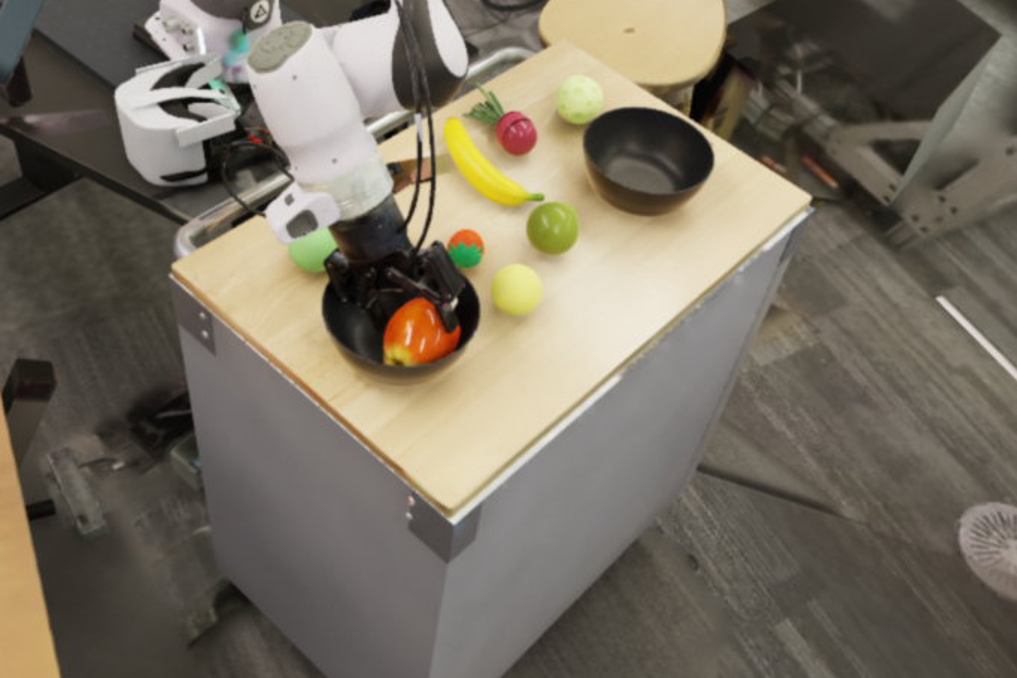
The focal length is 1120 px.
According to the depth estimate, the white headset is 1.54 metres from the camera.
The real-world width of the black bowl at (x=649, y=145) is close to 0.17 metres.
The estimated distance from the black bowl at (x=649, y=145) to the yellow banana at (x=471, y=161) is 0.26 metres.
